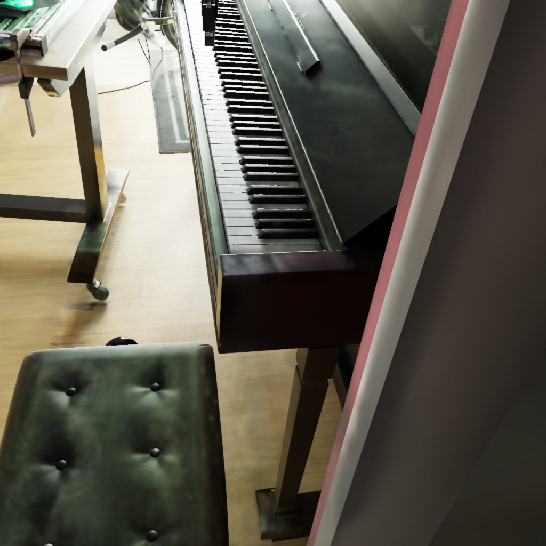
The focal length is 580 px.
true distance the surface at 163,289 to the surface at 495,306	1530 mm
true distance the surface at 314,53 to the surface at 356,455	822 mm
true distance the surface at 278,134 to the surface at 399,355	787 mm
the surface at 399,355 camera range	479 mm
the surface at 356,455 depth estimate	591 mm
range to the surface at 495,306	457 mm
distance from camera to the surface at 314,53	1138 mm
